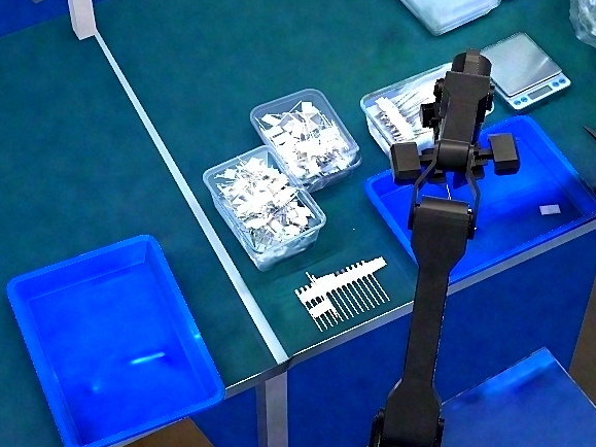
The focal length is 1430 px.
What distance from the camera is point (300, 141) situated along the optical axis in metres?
2.195

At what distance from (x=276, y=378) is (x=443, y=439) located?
28.6 centimetres

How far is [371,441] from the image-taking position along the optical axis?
71.20 inches

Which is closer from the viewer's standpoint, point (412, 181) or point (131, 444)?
point (412, 181)

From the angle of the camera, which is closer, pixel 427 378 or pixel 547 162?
pixel 427 378

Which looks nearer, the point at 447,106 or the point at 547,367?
the point at 447,106

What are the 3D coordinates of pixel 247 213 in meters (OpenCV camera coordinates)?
(-0.073, -0.014, 2.075)

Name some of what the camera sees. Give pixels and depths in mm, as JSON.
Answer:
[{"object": "blue tray", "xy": [154, 366], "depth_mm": 1984}, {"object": "clear bin", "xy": [364, 103], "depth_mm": 2204}, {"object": "silver digital scale", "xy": [534, 81], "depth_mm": 2282}]

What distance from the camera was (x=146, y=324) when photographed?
202.5 cm

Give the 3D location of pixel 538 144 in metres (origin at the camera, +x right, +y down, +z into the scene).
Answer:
(0.373, -0.122, 2.204)

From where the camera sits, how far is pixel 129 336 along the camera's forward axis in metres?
2.014

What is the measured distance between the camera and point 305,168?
216.5 cm

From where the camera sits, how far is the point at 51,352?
6.554 ft

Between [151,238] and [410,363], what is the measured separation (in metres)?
0.488

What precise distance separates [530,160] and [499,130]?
2.63 inches

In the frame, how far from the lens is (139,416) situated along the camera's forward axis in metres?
1.936

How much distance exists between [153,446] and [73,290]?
1.691 ft

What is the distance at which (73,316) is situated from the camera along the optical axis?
203.4 centimetres
